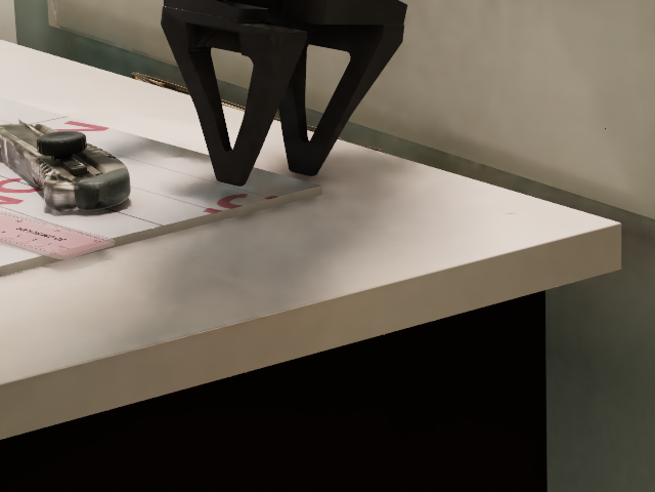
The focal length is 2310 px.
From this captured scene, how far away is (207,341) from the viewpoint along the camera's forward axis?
86.0 centimetres

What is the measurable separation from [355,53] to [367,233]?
0.11 metres

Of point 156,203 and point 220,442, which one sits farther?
point 156,203

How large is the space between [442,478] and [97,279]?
0.584 feet

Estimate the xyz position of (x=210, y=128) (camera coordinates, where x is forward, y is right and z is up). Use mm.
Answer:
(1018, -52, 52)

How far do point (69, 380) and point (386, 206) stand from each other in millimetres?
231

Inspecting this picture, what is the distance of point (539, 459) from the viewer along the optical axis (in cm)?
102.4

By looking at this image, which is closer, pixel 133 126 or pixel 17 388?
pixel 17 388

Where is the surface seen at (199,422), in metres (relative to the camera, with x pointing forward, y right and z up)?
(0.908, -0.050, -0.069)

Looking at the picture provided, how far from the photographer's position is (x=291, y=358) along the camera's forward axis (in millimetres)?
886

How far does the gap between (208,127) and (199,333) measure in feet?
0.60

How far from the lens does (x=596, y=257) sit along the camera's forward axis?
973 mm

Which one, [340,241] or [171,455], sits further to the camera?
[340,241]

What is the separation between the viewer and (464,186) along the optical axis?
104.4cm

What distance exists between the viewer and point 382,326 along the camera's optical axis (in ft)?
2.99

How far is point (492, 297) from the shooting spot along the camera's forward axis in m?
0.94

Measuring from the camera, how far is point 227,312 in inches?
34.60

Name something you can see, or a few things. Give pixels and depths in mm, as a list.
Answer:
- pink plastic ruler [55, 240]: 957 mm
